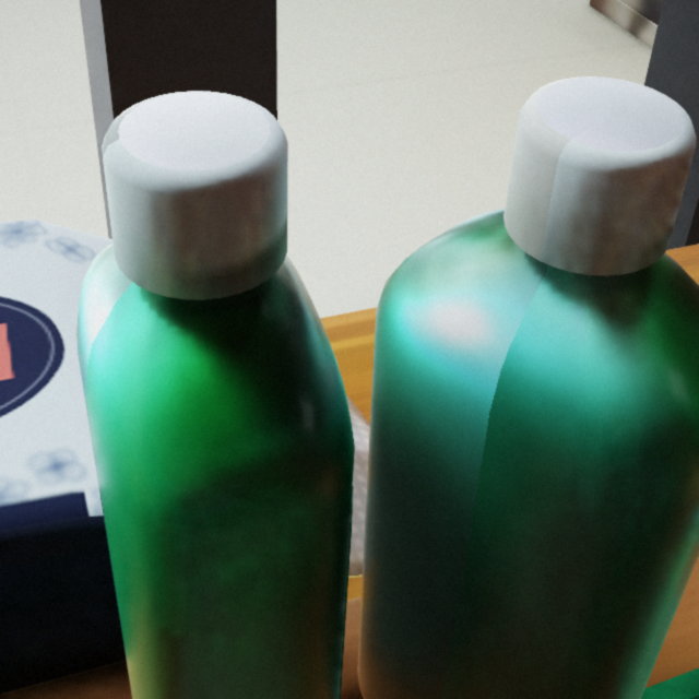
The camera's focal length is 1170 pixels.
Judging from the image, how far is pixel <695, 125> from pixel <204, 307>? Measure in cm.
Answer:
approximately 112.3 centimeters
Next, the distance between pixel <247, 175> and pixel <225, 636>. Measure in cm.
Answer:
approximately 9.0 centimeters
Estimate, in the real 3D scene, the distance from pixel <182, 232> to pixel <145, 324>. Measure in cm.
Answer:
approximately 2.3 centimeters
What's the distance to pixel <225, 636> from the camera position? Measure in cm.
Answer:
approximately 22.3 centimeters
nearer the camera? pixel <32, 274> or pixel <145, 324>
Answer:
pixel <145, 324>
What's the front-to-back distance from pixel <247, 175> to pixel <695, 125>, relative to the camera? Measure in cm.
Answer:
approximately 104.5 centimeters
Give the depth of pixel <204, 307> relative to the camera. Measure in cm.
Answer:
approximately 20.4 centimeters
What depth does the camera see pixel <182, 232> at? Measure in cm.
Answer:
approximately 18.9 centimeters
